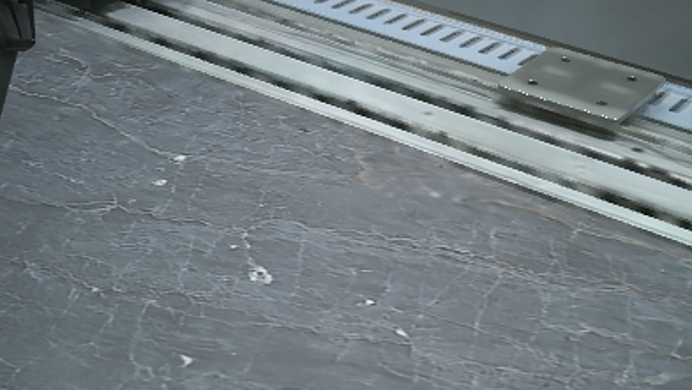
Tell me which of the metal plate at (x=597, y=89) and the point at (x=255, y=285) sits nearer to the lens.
point at (x=255, y=285)
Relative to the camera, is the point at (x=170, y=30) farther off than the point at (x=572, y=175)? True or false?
true
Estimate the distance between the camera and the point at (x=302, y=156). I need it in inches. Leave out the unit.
20.1
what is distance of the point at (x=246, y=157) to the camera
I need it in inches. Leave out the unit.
19.9
